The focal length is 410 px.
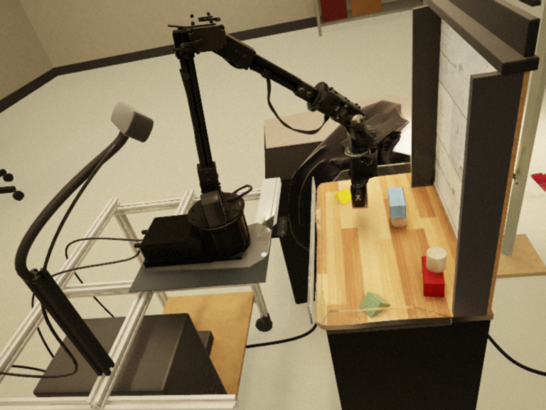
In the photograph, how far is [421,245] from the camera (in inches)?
28.10

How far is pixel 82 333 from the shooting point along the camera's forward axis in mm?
559

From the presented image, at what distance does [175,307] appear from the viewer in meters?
1.22

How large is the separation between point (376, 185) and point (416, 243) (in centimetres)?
20.2

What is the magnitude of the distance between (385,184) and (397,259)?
0.23 meters

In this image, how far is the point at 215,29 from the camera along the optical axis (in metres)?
0.52

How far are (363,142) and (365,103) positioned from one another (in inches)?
29.16

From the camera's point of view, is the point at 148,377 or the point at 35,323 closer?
the point at 148,377

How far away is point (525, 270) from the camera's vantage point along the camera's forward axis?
4.151ft

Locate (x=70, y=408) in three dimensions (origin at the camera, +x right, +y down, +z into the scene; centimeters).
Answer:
(-30.0, 30.0, 60.0)

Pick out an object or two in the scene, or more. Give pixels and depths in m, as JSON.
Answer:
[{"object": "red arch block", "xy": [434, 284], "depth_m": 0.605}, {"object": "blue block", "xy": [395, 203], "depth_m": 0.731}, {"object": "beige cylinder", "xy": [434, 257], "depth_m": 0.607}]

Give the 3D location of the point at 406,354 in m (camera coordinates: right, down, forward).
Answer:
(0.213, 0.240, 0.649)

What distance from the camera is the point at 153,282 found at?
73.5cm

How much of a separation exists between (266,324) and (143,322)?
551 millimetres

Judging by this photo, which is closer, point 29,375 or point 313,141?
point 29,375

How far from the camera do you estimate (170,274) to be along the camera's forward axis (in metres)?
0.74

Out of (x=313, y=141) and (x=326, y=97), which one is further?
(x=313, y=141)

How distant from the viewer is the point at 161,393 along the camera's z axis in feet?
2.18
